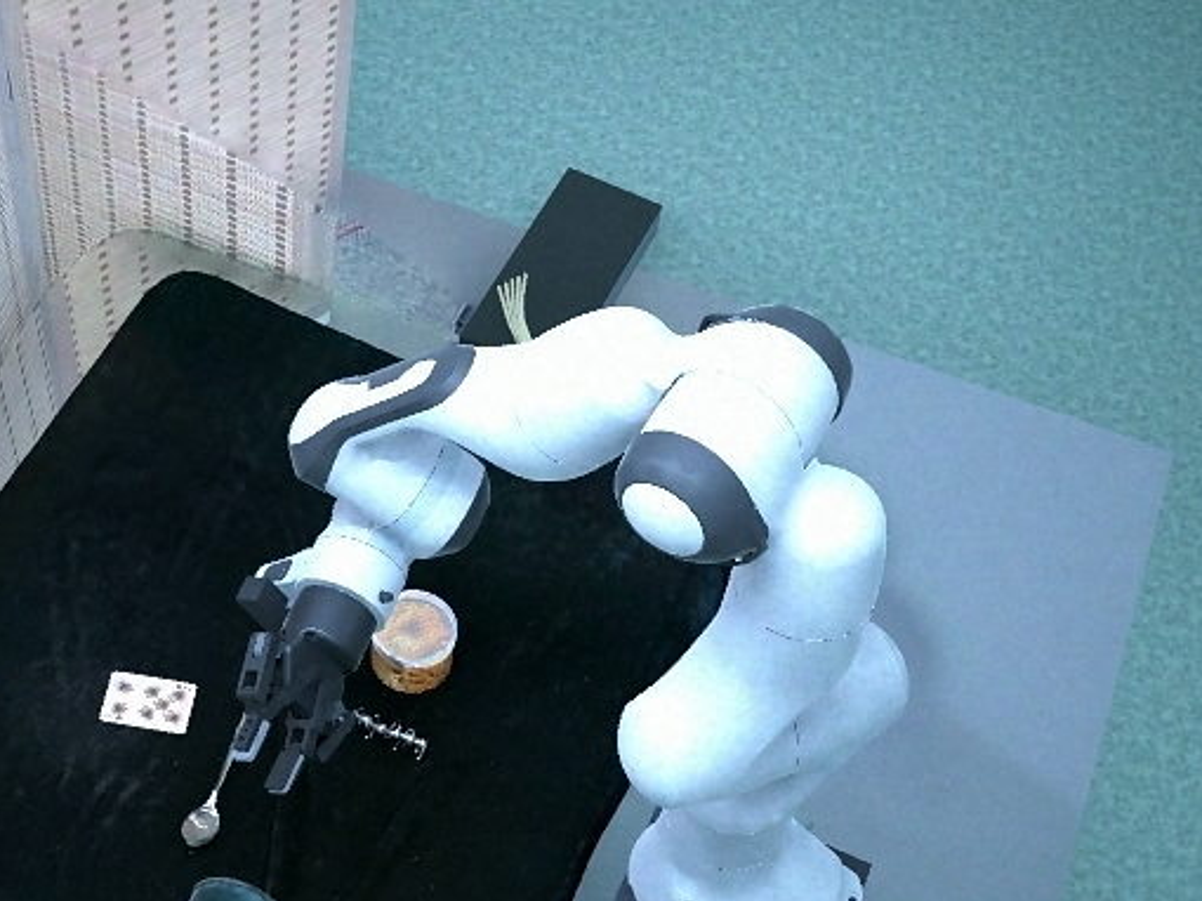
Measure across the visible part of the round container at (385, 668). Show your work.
True size ≈ 7.6 cm
Edges: (372, 666), (447, 673)
Size in pixels = √((447 − 372)² + (673 − 666)²) = 75 px
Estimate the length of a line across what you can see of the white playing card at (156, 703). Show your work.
True size ≈ 8.5 cm
Edges: (106, 695), (190, 709)
Size in pixels = √((190 − 106)² + (709 − 695)²) = 85 px
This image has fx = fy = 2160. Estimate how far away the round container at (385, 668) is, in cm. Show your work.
Depth = focal length × true size / size in pixels = 2160 × 7.6 / 75 = 218.9 cm
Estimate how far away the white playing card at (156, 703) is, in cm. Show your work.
Depth = focal length × true size / size in pixels = 2160 × 8.5 / 85 = 216.0 cm
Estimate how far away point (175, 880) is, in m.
2.053
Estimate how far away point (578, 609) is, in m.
2.254
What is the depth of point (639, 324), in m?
1.583
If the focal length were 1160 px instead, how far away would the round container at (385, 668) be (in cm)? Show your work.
Depth = focal length × true size / size in pixels = 1160 × 7.6 / 75 = 117.5 cm
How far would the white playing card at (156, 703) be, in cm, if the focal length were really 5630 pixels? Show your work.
Depth = focal length × true size / size in pixels = 5630 × 8.5 / 85 = 563.0 cm
